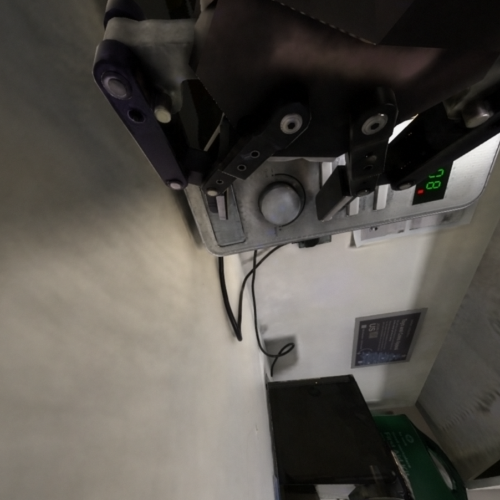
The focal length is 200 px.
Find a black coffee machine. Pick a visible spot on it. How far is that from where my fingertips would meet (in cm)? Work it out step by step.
Where the fingertips would meet: at (271, 212), depth ≈ 16.4 cm
Black coffee machine: at (361, 464), depth ≈ 40.8 cm
Ahead = object depth − fingertip depth = 40.8 − 16.4 = 24.4 cm
Right of the fingertips ≈ 22.0 cm
Down from the fingertips ≈ 45.9 cm
Total distance = √(ahead² + right² + down²) = √(24.4² + 22.0² + 45.9²) = 56.4 cm
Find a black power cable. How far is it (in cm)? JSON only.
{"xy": [239, 338], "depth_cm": 28.0}
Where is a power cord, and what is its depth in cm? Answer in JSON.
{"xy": [292, 344], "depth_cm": 59.2}
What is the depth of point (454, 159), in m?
0.087
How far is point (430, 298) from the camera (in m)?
0.648
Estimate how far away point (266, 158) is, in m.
0.078
